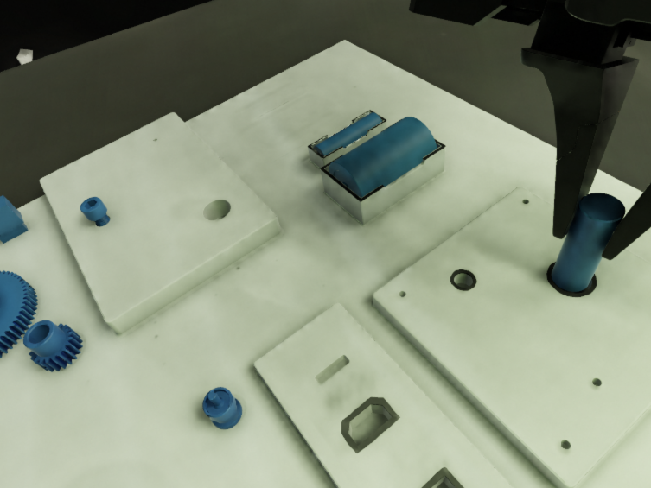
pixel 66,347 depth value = 233 mm
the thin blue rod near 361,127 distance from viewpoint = 304 mm
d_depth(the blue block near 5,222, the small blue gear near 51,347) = 67 mm
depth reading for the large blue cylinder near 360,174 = 253 mm
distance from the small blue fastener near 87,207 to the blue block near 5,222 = 67 mm
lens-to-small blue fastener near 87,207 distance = 274 mm
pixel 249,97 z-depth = 372 mm
